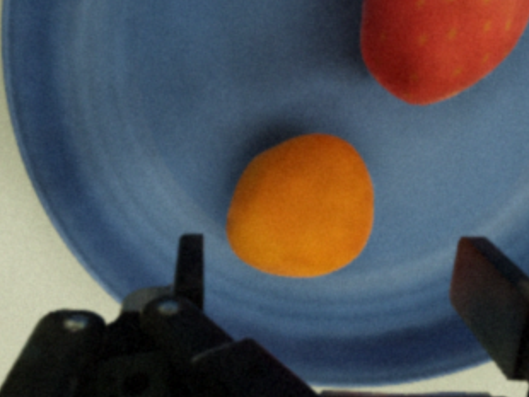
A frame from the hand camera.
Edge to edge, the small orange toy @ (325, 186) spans 5.1cm.
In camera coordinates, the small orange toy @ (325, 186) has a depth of 19.1cm.
